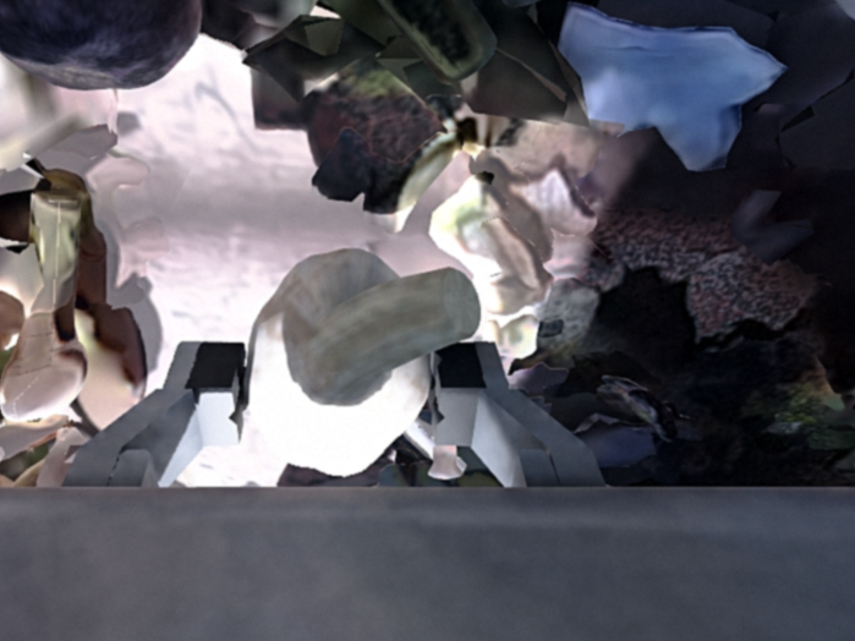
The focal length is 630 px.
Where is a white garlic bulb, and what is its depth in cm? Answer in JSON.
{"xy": [308, 374], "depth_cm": 12.4}
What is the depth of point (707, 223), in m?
0.19
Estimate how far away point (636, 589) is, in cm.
8.5
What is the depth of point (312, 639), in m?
0.08
